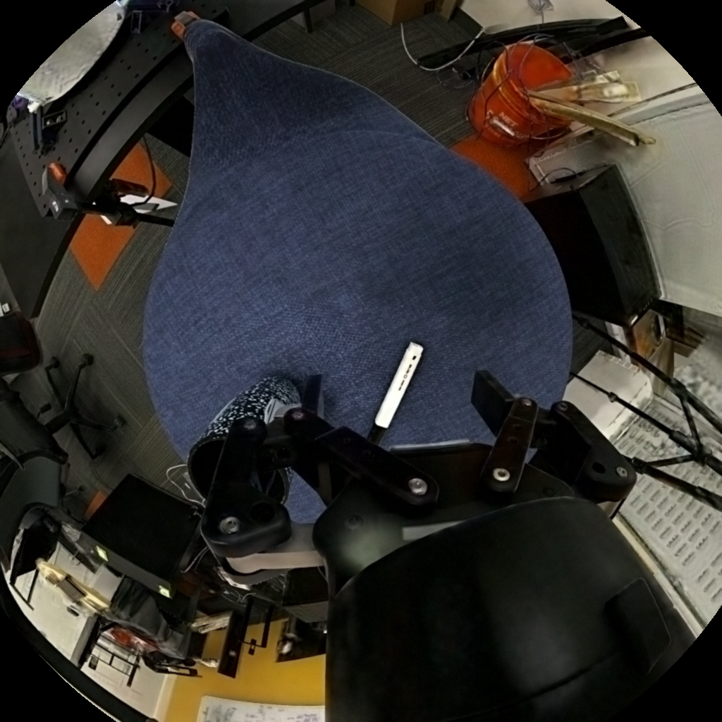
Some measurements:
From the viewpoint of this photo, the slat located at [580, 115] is 42 cm away.
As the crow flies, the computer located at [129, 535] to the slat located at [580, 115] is 224 cm.
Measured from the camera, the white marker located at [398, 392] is 34 cm away.
